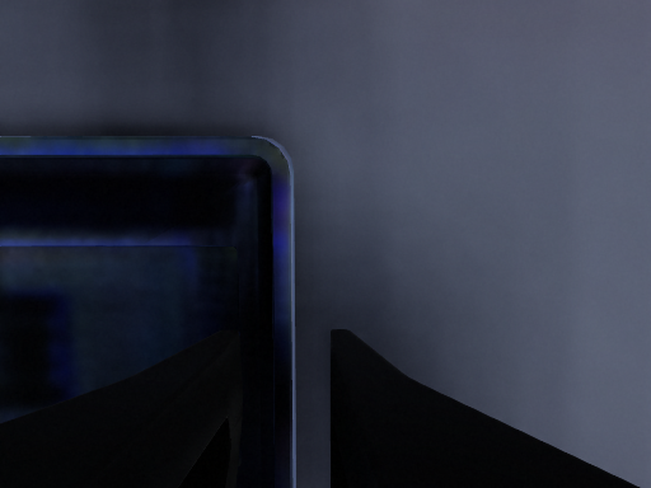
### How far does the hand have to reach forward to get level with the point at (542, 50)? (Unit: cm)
2.8 cm ahead.

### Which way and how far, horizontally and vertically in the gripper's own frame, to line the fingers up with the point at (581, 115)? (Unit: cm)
Move 4.9 cm to the right and 3.3 cm up.

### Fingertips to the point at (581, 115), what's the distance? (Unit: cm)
About 6.4 cm straight-line.

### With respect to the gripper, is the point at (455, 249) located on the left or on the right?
Going by the photo, right.

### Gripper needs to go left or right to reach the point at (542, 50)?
It's right for the point at (542, 50).

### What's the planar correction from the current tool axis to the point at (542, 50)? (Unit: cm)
To line the gripper up with the point at (542, 50) in its own frame, it should move 4.2 cm to the right and 4.3 cm up.

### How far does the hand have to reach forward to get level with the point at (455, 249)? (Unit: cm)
Something like 1.9 cm.

